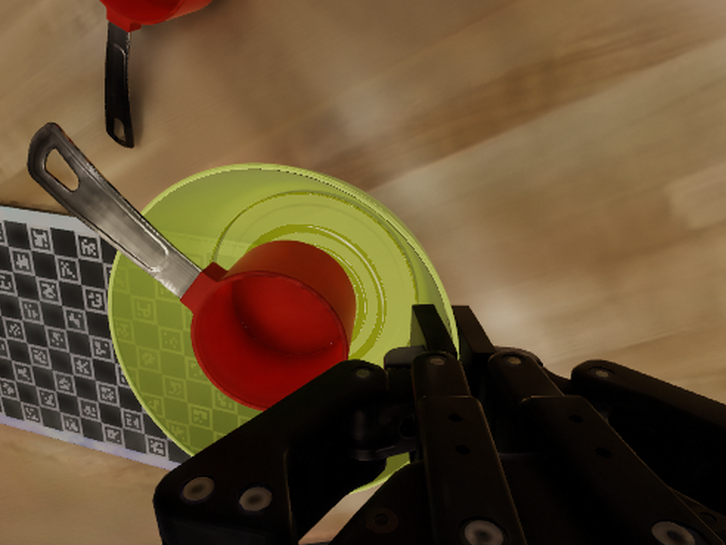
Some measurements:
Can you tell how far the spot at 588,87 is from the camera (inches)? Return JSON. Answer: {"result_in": 9.8}
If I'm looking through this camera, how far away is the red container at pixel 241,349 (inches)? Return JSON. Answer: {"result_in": 7.5}
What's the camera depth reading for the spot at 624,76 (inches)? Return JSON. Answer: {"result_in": 9.6}
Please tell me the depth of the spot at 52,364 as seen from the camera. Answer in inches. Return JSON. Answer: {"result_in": 14.9}
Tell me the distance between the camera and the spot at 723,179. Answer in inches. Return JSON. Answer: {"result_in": 9.8}
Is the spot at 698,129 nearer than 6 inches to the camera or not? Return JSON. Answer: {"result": false}
